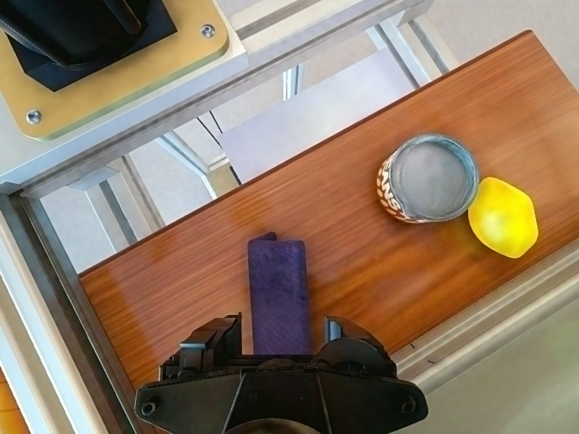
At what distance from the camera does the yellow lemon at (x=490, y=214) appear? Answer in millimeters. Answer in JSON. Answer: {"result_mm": 179}
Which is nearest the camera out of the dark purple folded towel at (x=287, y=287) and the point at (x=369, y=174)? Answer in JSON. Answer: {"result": "dark purple folded towel at (x=287, y=287)"}
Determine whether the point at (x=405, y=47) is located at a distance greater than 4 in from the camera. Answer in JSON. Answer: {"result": true}
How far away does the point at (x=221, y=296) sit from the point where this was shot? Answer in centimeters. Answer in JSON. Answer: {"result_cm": 20.2}
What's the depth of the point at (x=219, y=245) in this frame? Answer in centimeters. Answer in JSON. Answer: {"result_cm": 20.6}
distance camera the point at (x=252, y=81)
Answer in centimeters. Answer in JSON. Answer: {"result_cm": 21.0}
